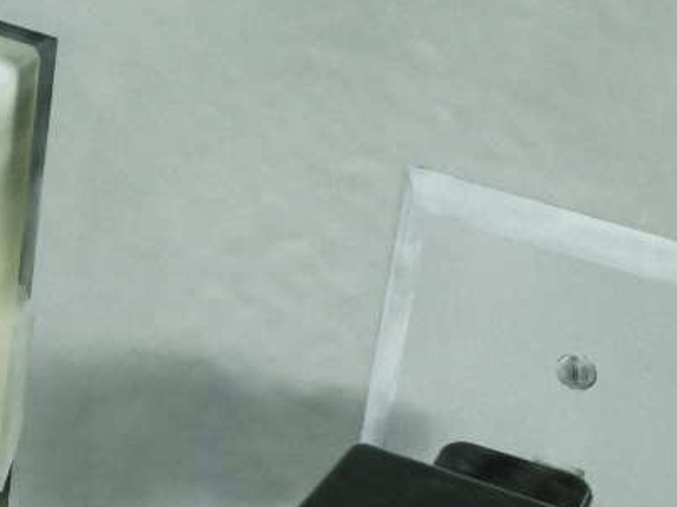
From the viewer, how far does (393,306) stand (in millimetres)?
366

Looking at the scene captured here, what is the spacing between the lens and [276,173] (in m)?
0.368

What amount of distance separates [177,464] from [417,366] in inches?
2.38

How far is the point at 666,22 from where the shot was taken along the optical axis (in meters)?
0.332

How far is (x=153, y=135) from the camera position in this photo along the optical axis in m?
0.374

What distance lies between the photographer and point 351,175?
0.363 meters

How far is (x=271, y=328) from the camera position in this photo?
38.2cm

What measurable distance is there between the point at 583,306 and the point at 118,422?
3.99 inches

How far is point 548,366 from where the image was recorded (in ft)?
1.181

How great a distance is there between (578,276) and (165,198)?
7.8 centimetres

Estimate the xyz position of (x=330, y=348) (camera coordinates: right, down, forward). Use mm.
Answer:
(-2, 17, 380)

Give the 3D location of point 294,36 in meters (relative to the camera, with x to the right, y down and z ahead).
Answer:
(-0.007, -0.037, 0.355)

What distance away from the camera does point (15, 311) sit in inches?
15.22

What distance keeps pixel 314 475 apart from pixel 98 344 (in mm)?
48

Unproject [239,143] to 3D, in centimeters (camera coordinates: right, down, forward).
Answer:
(-1.8, -2.0, 36.8)

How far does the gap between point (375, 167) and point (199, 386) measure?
0.203 feet

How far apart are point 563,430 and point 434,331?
0.091 feet

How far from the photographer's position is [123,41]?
1.205 ft
